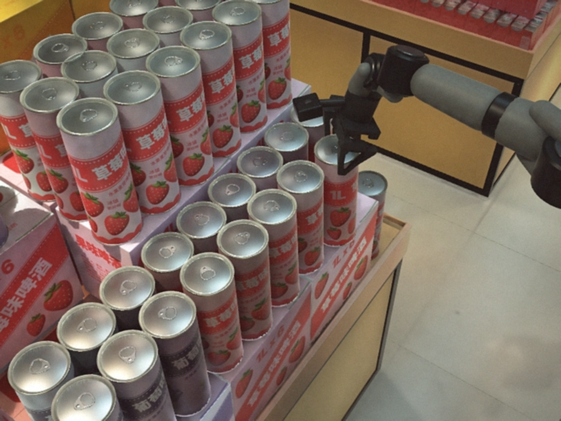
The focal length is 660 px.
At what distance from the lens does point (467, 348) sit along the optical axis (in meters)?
2.131

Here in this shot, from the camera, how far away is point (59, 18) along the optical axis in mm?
1135

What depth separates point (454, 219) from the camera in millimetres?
2525

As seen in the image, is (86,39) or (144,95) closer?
(144,95)

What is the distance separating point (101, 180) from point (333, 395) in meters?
1.037

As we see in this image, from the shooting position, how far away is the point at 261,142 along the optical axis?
120.3 cm

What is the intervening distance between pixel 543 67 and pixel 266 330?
1.819 metres

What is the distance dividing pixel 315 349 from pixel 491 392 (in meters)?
0.917

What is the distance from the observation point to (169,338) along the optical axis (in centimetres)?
89.4

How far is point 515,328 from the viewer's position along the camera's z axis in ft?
7.157

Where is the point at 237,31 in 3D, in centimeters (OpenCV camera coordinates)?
(-6.8, -28.2, 103.3)

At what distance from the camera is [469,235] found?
246.7 cm

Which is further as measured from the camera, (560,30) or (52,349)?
(560,30)

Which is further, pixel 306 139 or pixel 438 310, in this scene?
pixel 438 310

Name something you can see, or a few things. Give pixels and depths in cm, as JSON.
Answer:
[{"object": "red can", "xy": [101, 170], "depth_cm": 89.5}]

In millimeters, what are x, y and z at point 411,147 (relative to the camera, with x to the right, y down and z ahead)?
(532, -256, 2666)

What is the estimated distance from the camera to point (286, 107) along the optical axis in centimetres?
123.0

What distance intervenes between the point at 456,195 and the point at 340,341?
1309mm
